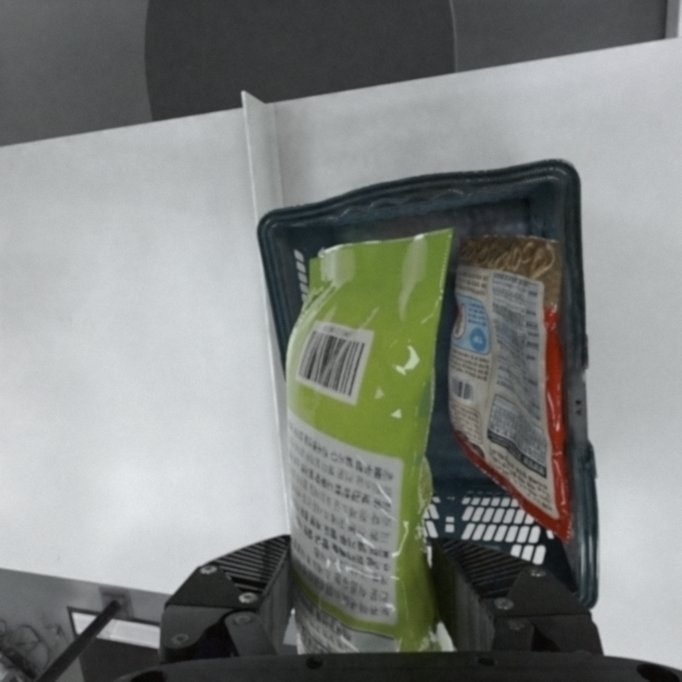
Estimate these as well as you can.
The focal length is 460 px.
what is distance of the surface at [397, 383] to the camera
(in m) Roughly 0.118 m from the viewpoint.
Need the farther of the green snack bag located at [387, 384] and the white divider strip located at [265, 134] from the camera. The white divider strip is further away.
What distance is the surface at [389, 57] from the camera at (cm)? 75.1 cm or so.
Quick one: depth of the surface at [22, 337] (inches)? Maybe 23.6 in.
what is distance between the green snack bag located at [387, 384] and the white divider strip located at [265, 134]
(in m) It's about 0.404 m.
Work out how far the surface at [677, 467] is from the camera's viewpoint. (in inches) Somewhere near 17.0 in.
